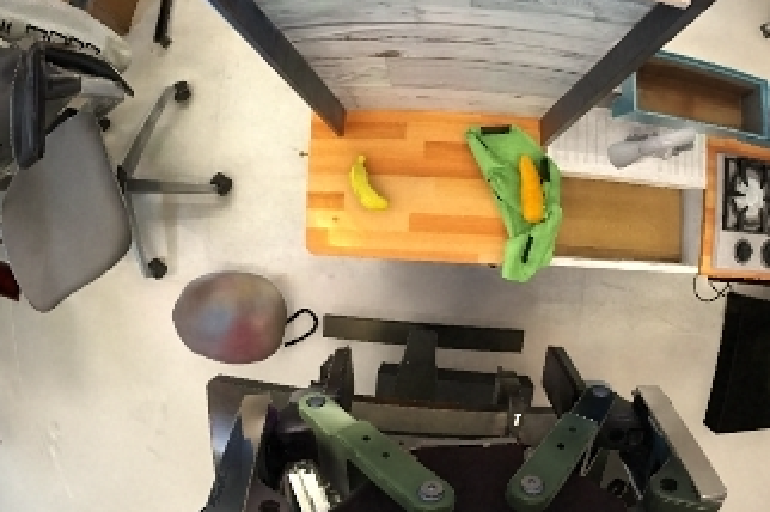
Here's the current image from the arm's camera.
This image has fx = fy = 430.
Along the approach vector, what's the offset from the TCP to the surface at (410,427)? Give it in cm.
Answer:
About 29.0cm
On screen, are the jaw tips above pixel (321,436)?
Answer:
Yes
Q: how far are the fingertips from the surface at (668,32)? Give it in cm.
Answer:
About 27.9cm
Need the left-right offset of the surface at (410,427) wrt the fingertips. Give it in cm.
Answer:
1.7cm left
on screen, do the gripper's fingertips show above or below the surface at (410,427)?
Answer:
Above
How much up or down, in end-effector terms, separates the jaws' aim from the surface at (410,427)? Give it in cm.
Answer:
28.1cm down
